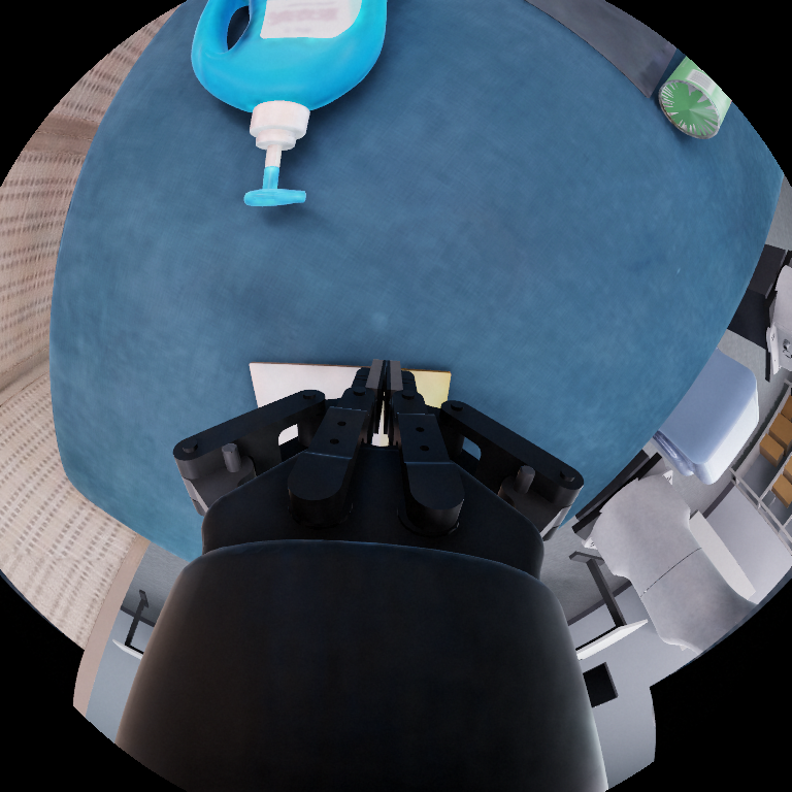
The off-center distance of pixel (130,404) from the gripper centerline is 272 millimetres left.
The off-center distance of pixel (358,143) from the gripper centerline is 20 millimetres left.
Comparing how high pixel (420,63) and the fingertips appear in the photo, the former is higher.
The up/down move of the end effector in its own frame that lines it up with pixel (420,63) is 217 millimetres up.
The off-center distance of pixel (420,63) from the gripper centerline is 23 millimetres right.
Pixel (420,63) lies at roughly 126 millimetres from the camera.
